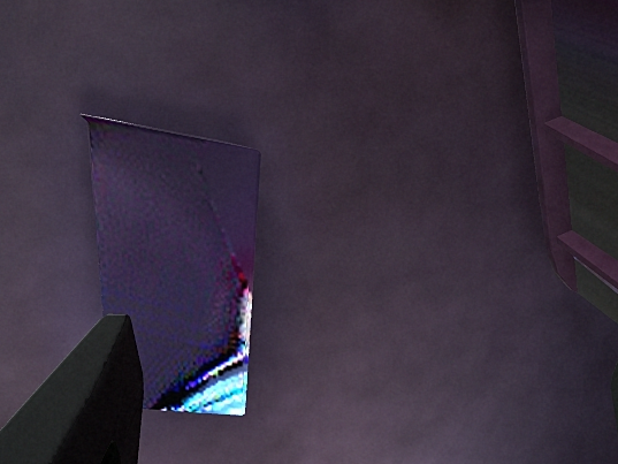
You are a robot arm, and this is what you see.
[request] what is distance between the pink-purple crate at x=532, y=2 and the flat purple rectangle at x=180, y=296
I need it in inches. Just the number.
[reply] 5.3
[request] Checking: how far is the point at x=584, y=243 from the point at x=242, y=204 (inches)? Just the number.
[reply] 4.5
[request] Please determine how far apart the point at x=573, y=232 and the point at x=205, y=236 are. I need it in inches. Just the number.
[reply] 4.9
